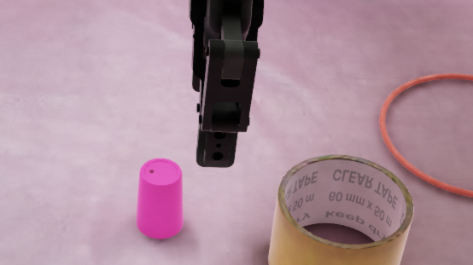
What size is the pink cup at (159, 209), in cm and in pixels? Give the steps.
Real size: about 5.4 cm
Edges: (159, 158), (159, 238)
Apparent size = 238 - 158 = 80 px
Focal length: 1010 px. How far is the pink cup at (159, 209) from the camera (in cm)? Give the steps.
Depth = focal length * real size / apparent size = 1010 * 5.4 / 80 = 68.2 cm
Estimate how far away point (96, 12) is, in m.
0.85
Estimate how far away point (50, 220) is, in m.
0.67
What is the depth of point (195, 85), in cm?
63.4
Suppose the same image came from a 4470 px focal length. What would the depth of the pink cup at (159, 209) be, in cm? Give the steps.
Depth = focal length * real size / apparent size = 4470 * 5.4 / 80 = 301.7 cm
